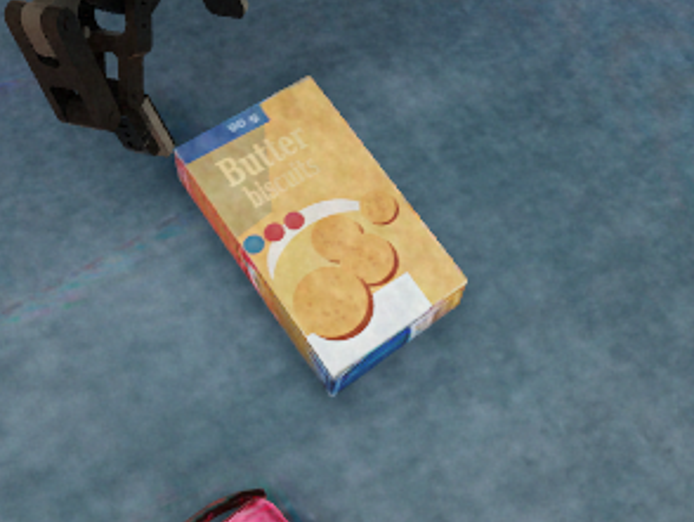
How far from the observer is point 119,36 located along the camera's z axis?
437mm

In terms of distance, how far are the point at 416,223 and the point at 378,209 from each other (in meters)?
0.022

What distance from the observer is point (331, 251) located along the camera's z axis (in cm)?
51.9

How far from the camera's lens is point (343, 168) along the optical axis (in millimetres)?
544

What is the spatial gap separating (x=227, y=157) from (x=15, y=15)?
0.162 metres

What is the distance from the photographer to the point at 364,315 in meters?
0.501

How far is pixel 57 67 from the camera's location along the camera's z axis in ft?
1.358

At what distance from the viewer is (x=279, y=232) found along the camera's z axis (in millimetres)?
524

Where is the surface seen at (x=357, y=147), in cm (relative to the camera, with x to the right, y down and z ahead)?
(0.7, -6.2, 55.1)

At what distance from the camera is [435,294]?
0.507 metres

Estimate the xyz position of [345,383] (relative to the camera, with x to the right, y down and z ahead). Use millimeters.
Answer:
(0, 64, 504)

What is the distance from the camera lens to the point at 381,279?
0.511 metres

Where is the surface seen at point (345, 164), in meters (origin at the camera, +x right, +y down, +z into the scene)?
(0.000, -0.052, 0.546)

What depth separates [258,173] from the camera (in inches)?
21.31

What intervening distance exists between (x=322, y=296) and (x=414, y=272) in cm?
5.0
